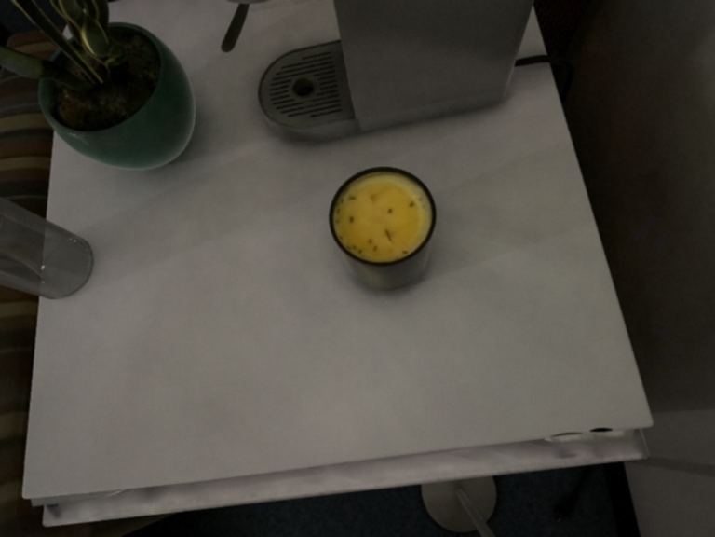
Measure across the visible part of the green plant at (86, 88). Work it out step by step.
Physical size ≈ 13.4 cm
Edge pixels: (55, 132), (133, 24)
Size in the image = √((133 − 55)² + (132 − 24)²) = 133 px
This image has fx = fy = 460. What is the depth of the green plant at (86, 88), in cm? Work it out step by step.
Distance from the camera = focal length × physical size / size in the image = 460 × 13.4 / 133 = 46.3 cm
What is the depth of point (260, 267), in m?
0.492
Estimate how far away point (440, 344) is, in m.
0.449
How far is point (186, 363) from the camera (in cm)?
47.1
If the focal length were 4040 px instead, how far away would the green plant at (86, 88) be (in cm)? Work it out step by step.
Distance from the camera = focal length × physical size / size in the image = 4040 × 13.4 / 133 = 407.0 cm
